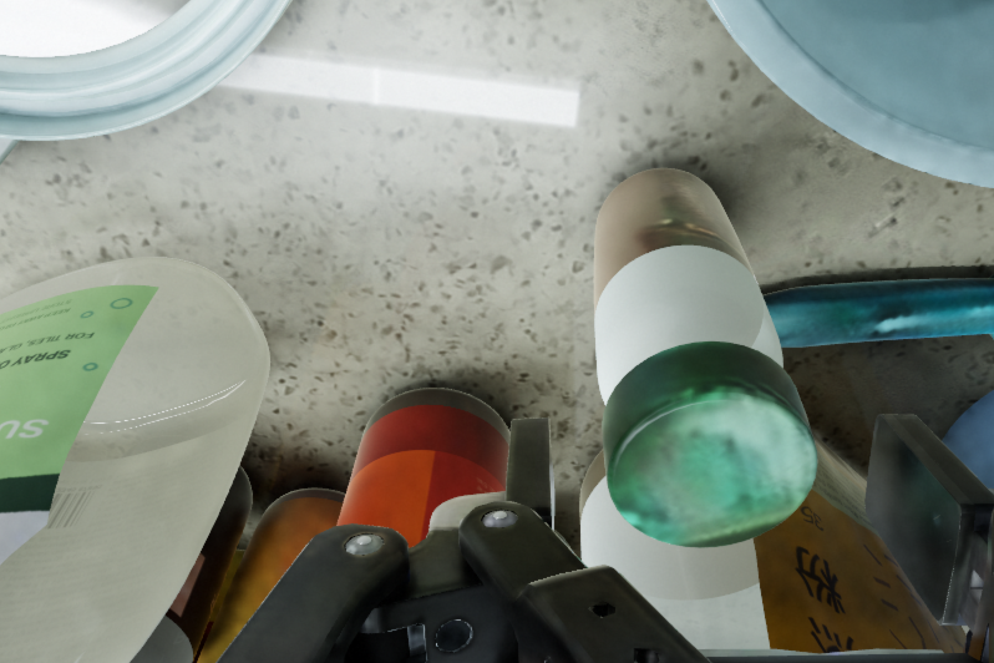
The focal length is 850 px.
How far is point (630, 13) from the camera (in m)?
0.221
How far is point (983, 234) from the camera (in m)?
0.257
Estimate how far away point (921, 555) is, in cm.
14.1
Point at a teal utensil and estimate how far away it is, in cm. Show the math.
Location: (896, 302)
Opposite edges: (899, 280), (903, 338)
Apparent span = sqrt((903 - 899)^2 + (338 - 280)^2) = 58 px
True span ≈ 1.8 cm
Depth = focal length * true span / apparent span = 850 * 1.8 / 58 = 26.4 cm
